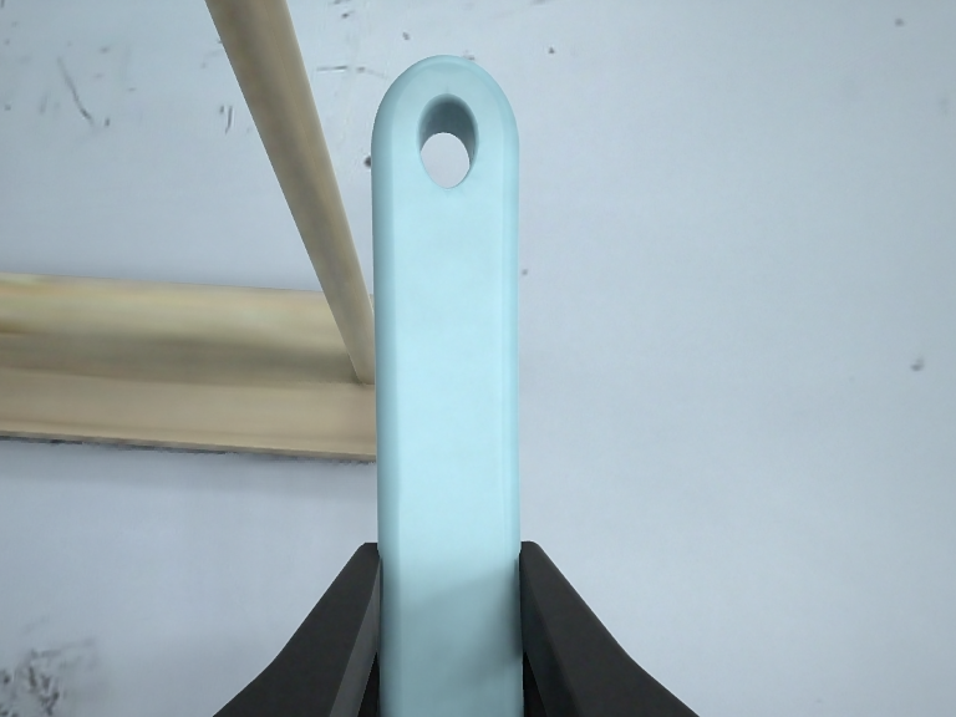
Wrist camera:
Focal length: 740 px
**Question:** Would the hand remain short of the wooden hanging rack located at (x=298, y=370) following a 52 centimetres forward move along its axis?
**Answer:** No

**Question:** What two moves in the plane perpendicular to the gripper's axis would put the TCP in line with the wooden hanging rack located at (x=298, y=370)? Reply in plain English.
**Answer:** In the gripper frame, pointing the fingers straight at the wooden hanging rack located at (x=298, y=370) calls for a shift of 6.7 centimetres to the left and 8.6 centimetres down.

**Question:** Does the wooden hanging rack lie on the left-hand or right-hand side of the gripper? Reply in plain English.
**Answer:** With respect to the fingers, the wooden hanging rack is located on the left.

